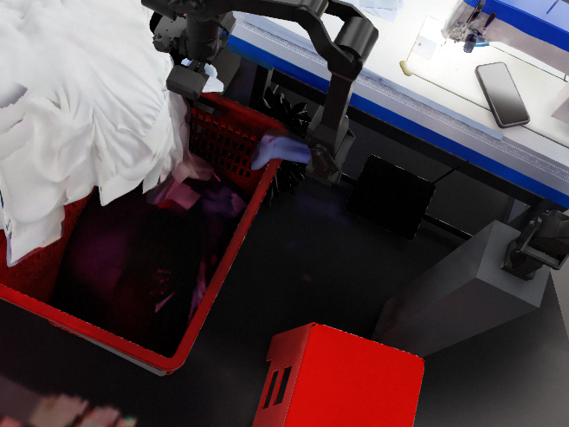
How far is the surface at (x=138, y=170) from me, looking through this camera?
4.2 ft
quick q: the mobile phone seen at (x=497, y=92) under 6.6 ft from the cam?
yep
I'd like the distance from the camera to the red stool seen at (x=324, y=420).
4.6 ft
What's the range from the camera to the surface at (x=213, y=402)?
6.0 ft
Which is nearer to us in this shot, the surface at (x=318, y=222) or the surface at (x=423, y=22)?
the surface at (x=423, y=22)
